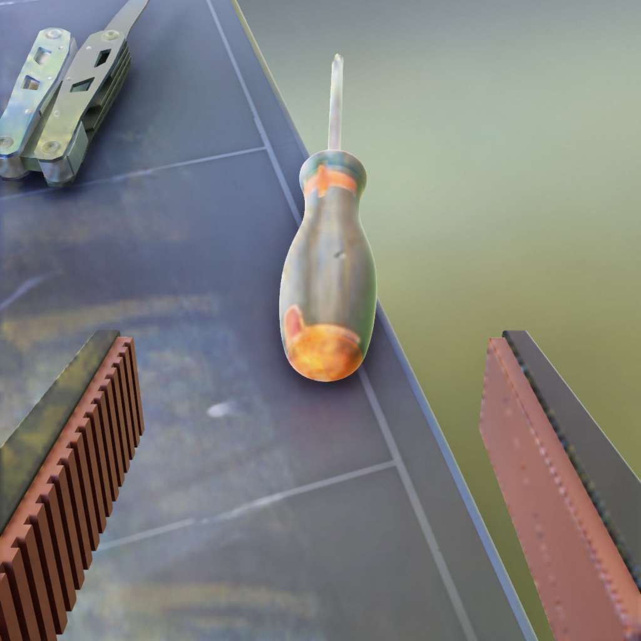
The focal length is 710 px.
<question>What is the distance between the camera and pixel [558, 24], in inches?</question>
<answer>Approx. 70.6 inches.</answer>
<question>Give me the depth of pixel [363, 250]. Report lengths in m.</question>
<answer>Approx. 0.274 metres.</answer>
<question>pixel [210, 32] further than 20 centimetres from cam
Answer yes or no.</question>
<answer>Yes.</answer>
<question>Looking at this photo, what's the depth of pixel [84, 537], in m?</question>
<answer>Approx. 0.109 metres.</answer>
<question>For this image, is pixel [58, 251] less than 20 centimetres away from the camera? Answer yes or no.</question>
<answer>No.</answer>
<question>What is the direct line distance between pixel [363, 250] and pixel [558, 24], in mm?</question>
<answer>Approx. 1778 millimetres.</answer>
